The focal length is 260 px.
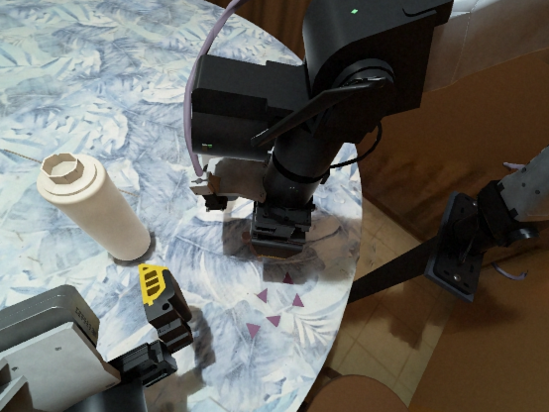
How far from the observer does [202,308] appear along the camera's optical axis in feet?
1.249

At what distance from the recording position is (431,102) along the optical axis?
3.080 feet

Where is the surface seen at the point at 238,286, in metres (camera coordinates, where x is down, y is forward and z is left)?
(0.123, 0.403, 0.055)

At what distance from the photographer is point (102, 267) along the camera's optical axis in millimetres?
387

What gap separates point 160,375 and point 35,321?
0.394ft

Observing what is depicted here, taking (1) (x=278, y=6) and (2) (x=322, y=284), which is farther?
(1) (x=278, y=6)

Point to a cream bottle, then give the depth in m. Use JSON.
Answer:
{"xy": [75, 185], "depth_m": 0.244}

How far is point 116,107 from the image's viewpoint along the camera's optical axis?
1.754 ft

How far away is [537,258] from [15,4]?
1791mm

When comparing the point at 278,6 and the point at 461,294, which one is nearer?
the point at 461,294

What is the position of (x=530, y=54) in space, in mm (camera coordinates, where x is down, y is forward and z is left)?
(-404, 704, -686)

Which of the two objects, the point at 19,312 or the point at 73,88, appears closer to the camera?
the point at 19,312

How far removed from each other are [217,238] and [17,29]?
681 mm

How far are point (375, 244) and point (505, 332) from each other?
56.9cm

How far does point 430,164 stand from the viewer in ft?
3.561

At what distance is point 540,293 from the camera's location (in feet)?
2.847

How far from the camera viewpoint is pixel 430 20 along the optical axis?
0.123 metres

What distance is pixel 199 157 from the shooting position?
506 millimetres
